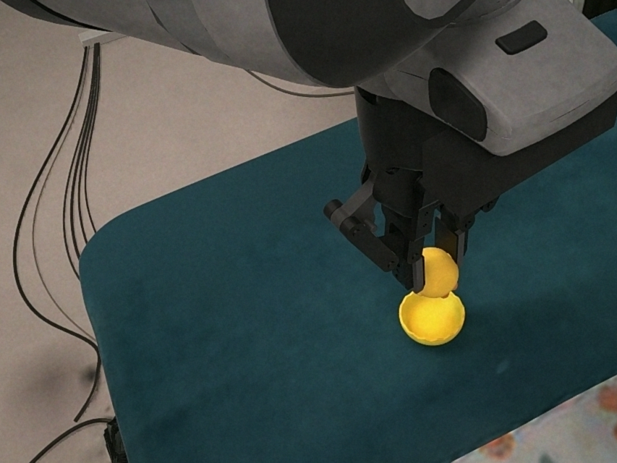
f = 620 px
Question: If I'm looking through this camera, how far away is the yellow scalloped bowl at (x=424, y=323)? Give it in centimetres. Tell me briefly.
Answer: In this image, the depth of the yellow scalloped bowl at (x=424, y=323) is roughly 46.8 centimetres.

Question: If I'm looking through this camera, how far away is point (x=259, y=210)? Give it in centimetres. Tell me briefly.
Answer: In this image, the depth of point (x=259, y=210) is roughly 58.0 centimetres.

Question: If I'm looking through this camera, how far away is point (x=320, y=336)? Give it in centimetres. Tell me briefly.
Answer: In this image, the depth of point (x=320, y=336) is roughly 47.8 centimetres.

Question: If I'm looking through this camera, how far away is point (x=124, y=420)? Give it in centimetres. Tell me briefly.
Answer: In this image, the depth of point (x=124, y=420) is roughly 45.7 centimetres.

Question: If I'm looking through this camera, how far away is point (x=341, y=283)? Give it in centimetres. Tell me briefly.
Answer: In this image, the depth of point (x=341, y=283) is roughly 50.9 centimetres.

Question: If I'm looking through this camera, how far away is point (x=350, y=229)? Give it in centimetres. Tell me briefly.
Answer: In this image, the depth of point (x=350, y=229) is roughly 32.9 centimetres.

